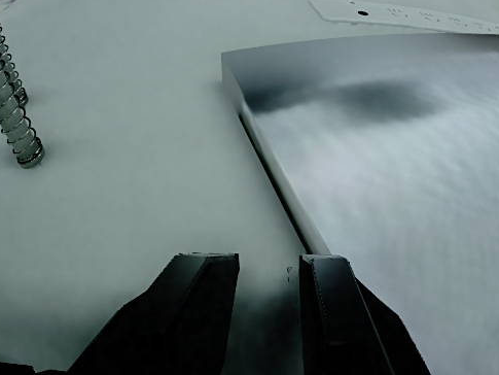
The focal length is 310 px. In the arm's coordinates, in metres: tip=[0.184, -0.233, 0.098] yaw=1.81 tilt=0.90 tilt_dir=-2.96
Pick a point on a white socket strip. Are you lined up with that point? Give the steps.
White socket strip: at (453, 21)
Going straight down, the gripper lands at: (268, 273)
Gap right in the picture ≈ 0.193 m
Gap up in the picture ≈ 0.276 m
Picture right, in the arm's axes = (cos(yaw), sin(yaw)) = (cos(1.81), sin(1.81)) = (-0.237, 0.972)
Picture up, in the arm's axes = (-sin(yaw), cos(yaw)) = (-0.972, -0.237)
Move = gap right * picture right + gap up * picture up = 0.193 * (-0.237, 0.972) + 0.276 * (-0.972, -0.237) = (-0.314, 0.122) m
Target = tip + move = (0.184, -0.233) + (-0.314, 0.122) = (-0.130, -0.111) m
Distance to move = sqrt((-0.314)^2 + 0.122^2) = 0.337 m
Lined up (within 0.02 m)? 0.337 >= 0.02, so no
